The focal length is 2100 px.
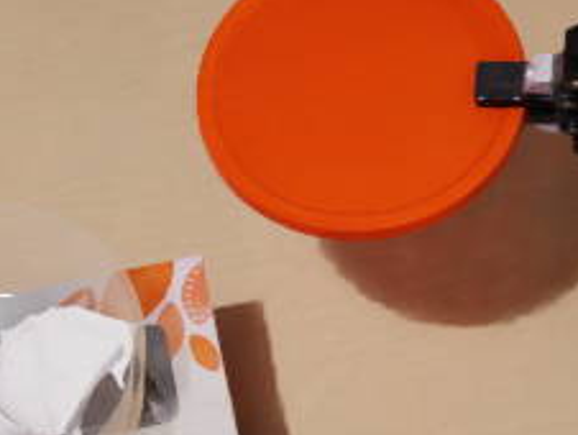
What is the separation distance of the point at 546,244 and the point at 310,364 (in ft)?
0.504

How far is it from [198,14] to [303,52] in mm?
284

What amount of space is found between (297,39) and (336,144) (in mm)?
62

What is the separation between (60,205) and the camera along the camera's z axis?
1228 millimetres

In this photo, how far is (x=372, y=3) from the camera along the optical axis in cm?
101.8

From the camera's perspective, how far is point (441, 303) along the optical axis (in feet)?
3.901

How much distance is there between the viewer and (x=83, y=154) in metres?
1.242

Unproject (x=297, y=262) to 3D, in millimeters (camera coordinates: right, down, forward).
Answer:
(5, 26, 1205)

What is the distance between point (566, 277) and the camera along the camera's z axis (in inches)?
46.96

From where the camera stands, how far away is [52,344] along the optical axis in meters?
1.013

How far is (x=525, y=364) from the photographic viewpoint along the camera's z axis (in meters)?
1.170

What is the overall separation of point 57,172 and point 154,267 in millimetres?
182

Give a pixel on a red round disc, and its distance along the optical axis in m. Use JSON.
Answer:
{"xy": [313, 124], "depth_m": 0.990}

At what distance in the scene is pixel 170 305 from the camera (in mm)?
1066

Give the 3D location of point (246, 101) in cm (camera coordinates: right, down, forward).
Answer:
(-2.0, -5.5, 100.0)
